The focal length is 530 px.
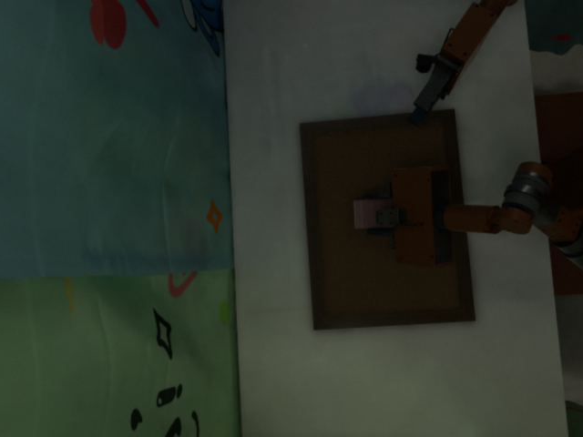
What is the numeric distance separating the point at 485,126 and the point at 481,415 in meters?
0.544

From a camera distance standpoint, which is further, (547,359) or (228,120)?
(228,120)

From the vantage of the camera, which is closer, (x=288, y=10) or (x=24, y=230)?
(x=24, y=230)

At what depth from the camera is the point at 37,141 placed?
445 millimetres

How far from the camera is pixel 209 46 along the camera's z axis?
0.961 m

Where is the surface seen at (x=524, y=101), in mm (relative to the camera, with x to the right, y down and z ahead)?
(447, -225, 1009)

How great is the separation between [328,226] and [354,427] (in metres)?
0.382

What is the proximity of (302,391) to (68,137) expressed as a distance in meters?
0.697

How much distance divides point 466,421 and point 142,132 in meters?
0.767

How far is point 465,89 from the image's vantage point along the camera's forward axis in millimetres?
1024

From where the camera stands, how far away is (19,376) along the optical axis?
15.78 inches

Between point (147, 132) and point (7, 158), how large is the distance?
0.255m

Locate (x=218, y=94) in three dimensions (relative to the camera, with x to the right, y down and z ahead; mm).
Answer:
(-135, -230, 980)

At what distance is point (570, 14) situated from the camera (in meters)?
1.372

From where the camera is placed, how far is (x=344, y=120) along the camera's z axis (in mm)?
1033

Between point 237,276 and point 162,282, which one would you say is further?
point 237,276

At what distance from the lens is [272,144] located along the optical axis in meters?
1.061

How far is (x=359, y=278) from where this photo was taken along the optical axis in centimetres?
100.5

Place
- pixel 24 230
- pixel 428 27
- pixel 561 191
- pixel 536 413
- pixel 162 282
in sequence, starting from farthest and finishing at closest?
pixel 561 191 > pixel 428 27 > pixel 536 413 > pixel 162 282 > pixel 24 230

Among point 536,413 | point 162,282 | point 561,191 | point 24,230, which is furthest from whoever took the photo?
point 561,191

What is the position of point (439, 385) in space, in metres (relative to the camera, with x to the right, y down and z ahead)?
(0.276, 0.311, 0.981)

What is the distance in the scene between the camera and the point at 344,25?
3.495ft

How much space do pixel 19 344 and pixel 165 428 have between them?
0.351 meters
